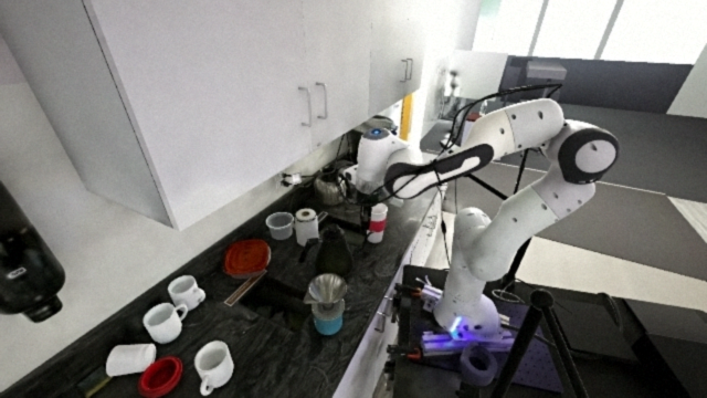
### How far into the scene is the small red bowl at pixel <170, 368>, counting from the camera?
76.4 centimetres

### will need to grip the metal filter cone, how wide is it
10.9 centimetres

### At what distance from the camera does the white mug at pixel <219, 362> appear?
78.0 centimetres

